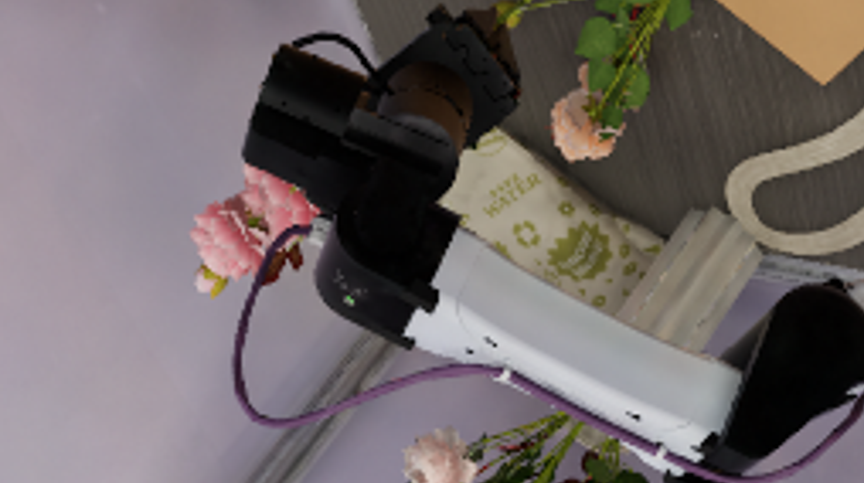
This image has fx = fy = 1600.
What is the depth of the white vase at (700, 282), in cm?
141.6
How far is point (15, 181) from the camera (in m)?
1.31
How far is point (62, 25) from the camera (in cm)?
131.1
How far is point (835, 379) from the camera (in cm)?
88.5
